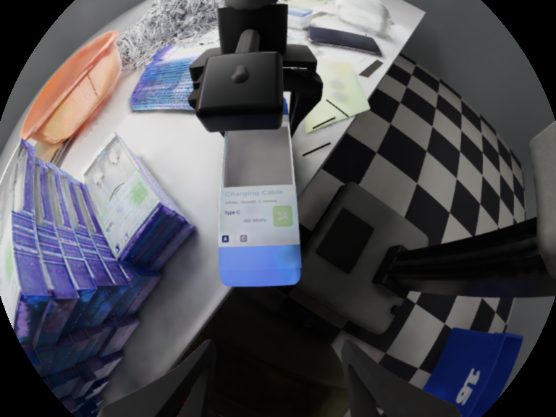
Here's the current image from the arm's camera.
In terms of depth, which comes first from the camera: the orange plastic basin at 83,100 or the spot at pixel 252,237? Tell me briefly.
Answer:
The spot at pixel 252,237 is the nearer one.
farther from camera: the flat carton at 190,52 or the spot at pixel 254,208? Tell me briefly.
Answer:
It would be the flat carton at 190,52.
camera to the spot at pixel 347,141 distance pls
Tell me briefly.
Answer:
Somewhere near 1041 mm.
